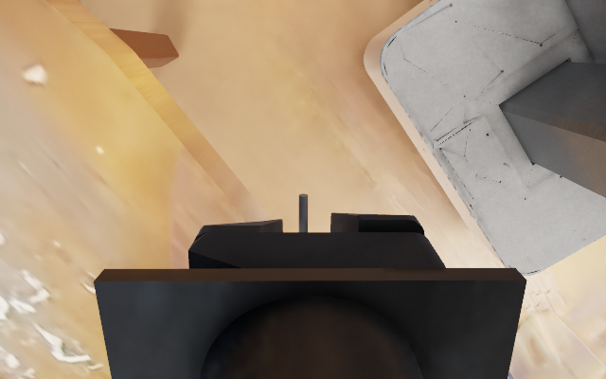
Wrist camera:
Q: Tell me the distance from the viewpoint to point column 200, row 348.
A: 10.5 cm
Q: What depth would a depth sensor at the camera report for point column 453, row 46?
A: 64.1 cm
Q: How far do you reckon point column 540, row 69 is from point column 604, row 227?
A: 30.7 cm
